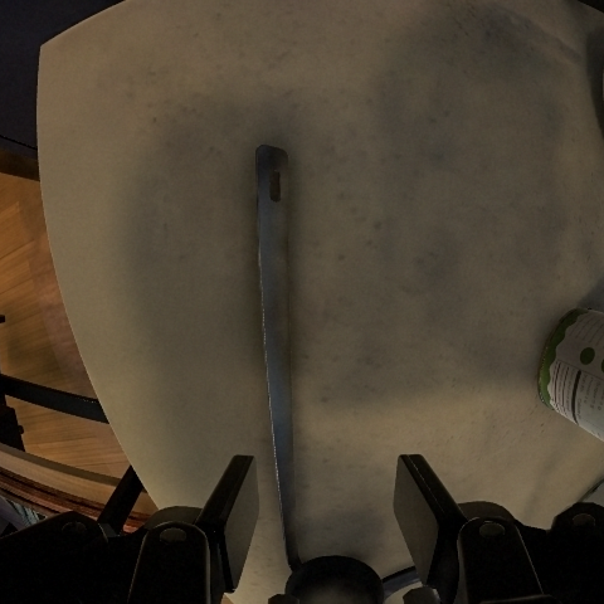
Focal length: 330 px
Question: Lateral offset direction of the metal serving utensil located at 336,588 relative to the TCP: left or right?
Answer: Right, I think.

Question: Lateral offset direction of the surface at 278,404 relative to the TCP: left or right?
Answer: Left, I think.

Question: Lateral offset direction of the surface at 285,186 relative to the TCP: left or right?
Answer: Left, I think.

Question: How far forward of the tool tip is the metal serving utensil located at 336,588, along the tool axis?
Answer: Approx. 3.3in.

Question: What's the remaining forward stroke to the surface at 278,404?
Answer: 2.3in forward.

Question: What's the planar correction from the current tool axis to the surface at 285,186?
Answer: It's 0.7in left and 4.2in up.

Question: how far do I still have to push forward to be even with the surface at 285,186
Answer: The surface at 285,186: 1.9in.

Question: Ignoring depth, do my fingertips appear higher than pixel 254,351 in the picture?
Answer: No.

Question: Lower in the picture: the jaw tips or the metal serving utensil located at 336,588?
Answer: In the picture, the metal serving utensil located at 336,588 appears lower than the jaw tips.

